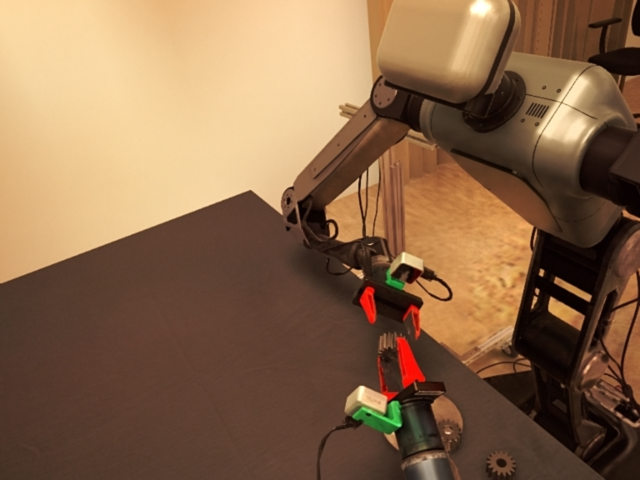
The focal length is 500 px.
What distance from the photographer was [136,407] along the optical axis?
983mm

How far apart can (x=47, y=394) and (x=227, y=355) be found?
375 mm

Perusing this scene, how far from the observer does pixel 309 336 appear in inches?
42.75

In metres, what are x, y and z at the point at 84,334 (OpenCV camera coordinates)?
(-0.554, 0.223, 1.188)

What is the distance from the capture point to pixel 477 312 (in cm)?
236.2

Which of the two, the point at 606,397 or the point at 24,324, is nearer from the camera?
the point at 24,324

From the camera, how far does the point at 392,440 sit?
2.760ft

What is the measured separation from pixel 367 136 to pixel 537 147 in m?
0.375

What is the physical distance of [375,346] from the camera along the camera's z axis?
1036 millimetres

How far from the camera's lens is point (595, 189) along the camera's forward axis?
0.634 meters

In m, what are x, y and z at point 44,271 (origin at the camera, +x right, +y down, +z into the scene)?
(-0.791, 0.090, 1.448)

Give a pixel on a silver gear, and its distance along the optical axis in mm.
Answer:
[498, 472], 753 mm

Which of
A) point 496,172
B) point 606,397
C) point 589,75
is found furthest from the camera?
point 606,397

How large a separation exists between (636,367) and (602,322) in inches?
47.34

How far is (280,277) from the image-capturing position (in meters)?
1.278

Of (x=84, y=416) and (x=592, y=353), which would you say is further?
(x=592, y=353)

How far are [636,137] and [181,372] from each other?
89.1cm

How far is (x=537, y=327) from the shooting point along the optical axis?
3.855 feet
